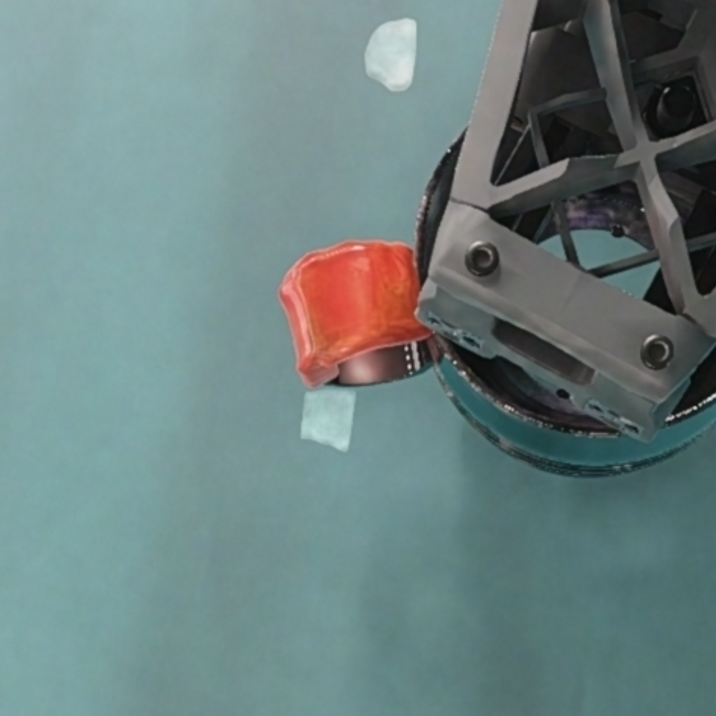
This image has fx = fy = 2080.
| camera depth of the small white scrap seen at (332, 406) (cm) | 48.9 |
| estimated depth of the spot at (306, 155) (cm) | 50.4 |
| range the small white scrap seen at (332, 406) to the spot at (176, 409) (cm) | 3.7 |
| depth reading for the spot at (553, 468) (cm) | 43.6 |
